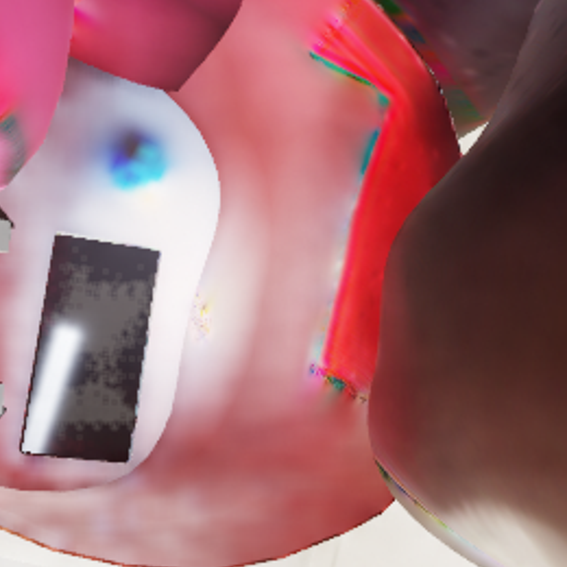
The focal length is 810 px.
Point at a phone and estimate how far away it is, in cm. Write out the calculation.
Pixel: (121, 297)
Edges: (74, 459), (106, 240)
Size in pixels = √((106 - 74)² + (459 - 240)²) = 221 px
Real size ≈ 13.7 cm
Depth = focal length · real size / size in pixels = 810 · 13.7 / 221 = 50.2 cm
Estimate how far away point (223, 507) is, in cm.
39.2
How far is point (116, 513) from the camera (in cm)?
40.4
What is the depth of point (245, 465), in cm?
43.5
